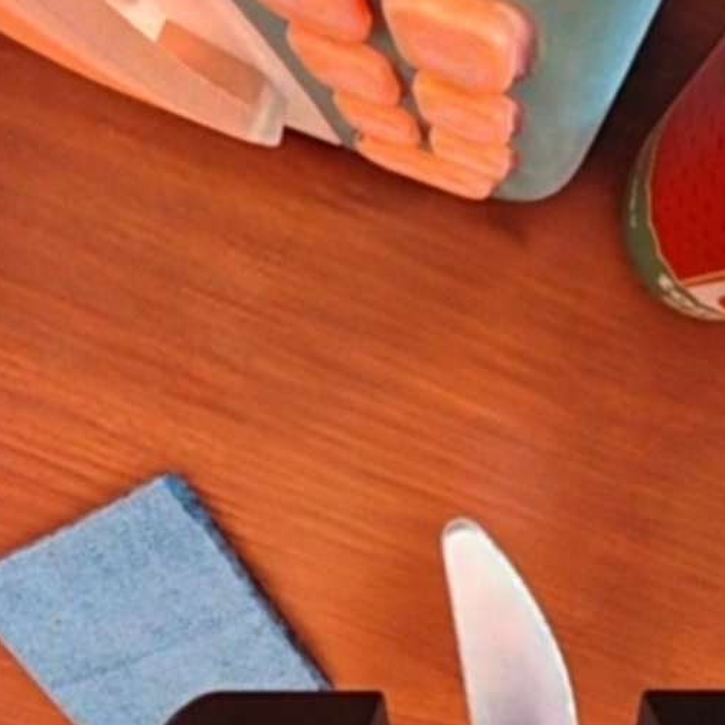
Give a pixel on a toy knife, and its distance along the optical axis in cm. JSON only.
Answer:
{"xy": [510, 662], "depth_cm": 10.1}

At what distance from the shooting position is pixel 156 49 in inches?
4.09

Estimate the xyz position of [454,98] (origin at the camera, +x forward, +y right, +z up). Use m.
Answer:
(0.091, 0.019, 0.040)

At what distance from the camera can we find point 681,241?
0.345 feet

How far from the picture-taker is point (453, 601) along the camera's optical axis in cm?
10.5

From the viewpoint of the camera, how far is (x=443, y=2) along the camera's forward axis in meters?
0.069

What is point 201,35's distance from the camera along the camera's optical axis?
139mm

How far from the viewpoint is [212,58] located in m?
0.139

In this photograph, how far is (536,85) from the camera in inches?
3.15

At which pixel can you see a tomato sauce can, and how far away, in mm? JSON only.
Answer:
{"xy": [698, 274], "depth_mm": 105}

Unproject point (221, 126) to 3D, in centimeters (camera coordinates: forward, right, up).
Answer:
(12.4, -2.2, 4.2)

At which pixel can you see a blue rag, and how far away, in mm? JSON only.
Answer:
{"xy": [152, 598], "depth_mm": 198}

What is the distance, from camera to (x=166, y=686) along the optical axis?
201 millimetres
